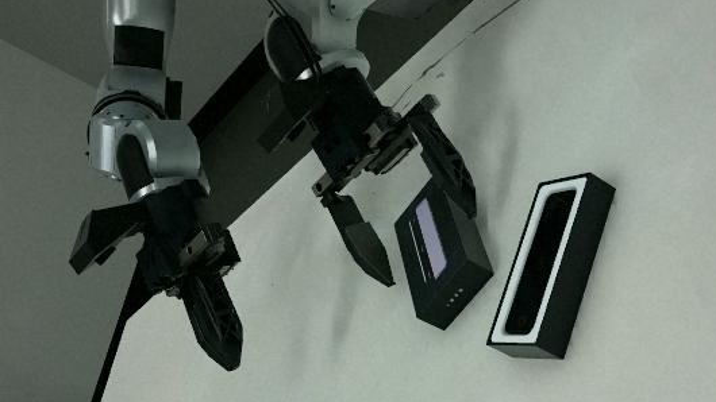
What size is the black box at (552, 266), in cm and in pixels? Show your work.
Physical span ≈ 10.9 cm
Edge pixels: (522, 358), (583, 172)
Apparent span = sqrt((583 - 522)^2 + (358 - 172)^2) = 196 px
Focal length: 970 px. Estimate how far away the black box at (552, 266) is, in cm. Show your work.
Depth = focal length * physical span / apparent span = 970 * 10.9 / 196 = 53.9 cm
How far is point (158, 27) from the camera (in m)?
0.893
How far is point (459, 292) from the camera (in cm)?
61.5
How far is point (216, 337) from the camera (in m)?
0.698
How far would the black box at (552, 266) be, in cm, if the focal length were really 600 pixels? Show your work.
Depth = focal length * physical span / apparent span = 600 * 10.9 / 196 = 33.4 cm
